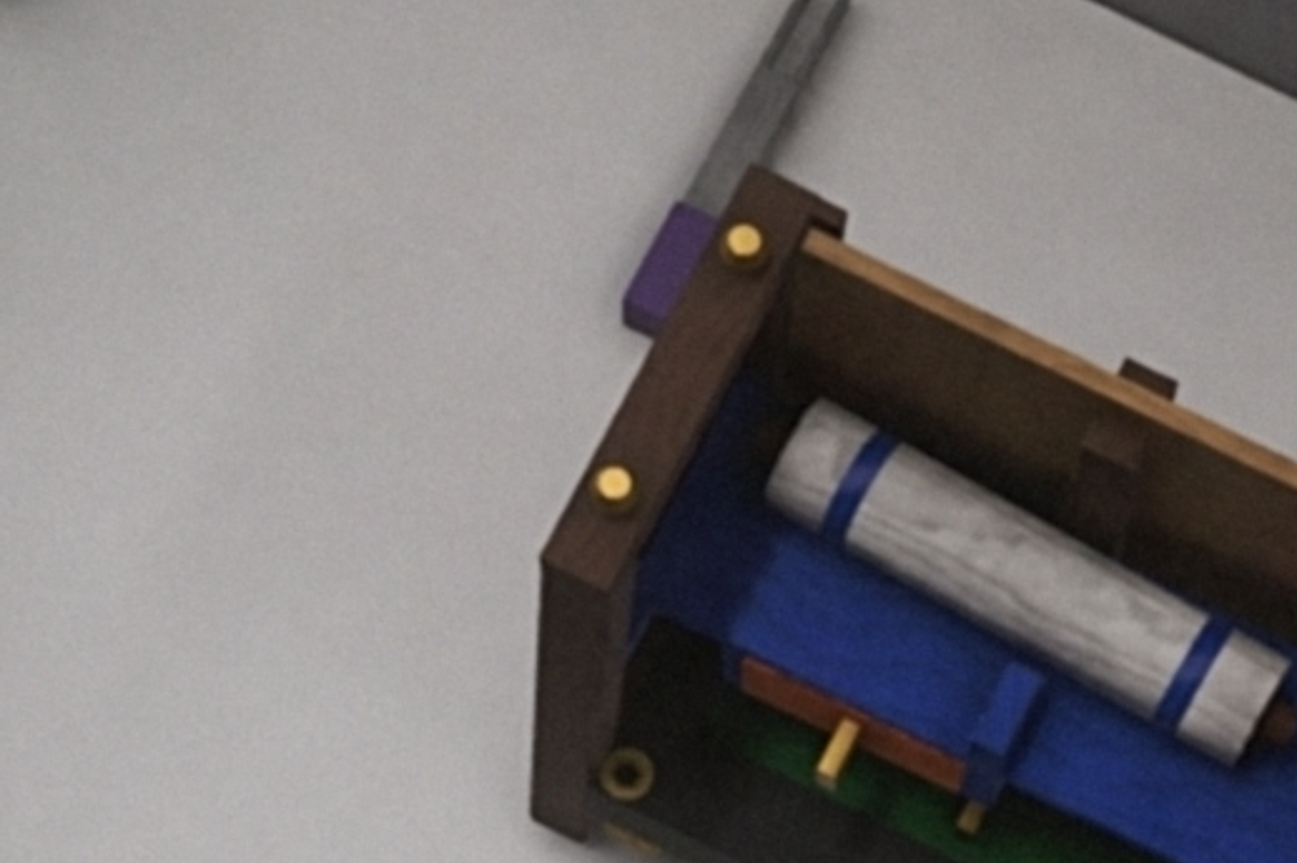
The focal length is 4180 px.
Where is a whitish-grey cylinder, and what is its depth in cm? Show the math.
Location: (1120, 628)
Opposite edges: (758, 430), (1294, 733)
Size in the image = √((1294 − 758)² + (733 − 430)²) = 616 px
Actual size ≈ 13.2 cm
Depth = focal length × actual size ÷ size in the image = 4180 × 13.2 ÷ 616 = 89.6 cm
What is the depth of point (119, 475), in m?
1.046
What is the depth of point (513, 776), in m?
1.036
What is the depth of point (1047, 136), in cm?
107.7
